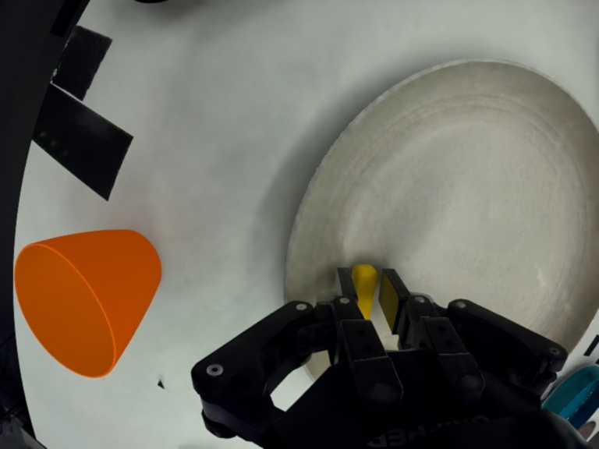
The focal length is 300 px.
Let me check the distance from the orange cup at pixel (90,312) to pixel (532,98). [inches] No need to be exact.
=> 12 in.
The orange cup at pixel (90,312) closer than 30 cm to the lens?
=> Yes.
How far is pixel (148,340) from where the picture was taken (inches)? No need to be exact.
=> 8 in.
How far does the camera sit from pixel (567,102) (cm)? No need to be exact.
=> 12 cm.
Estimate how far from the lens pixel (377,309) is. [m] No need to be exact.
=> 0.18 m.
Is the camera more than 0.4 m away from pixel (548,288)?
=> No.
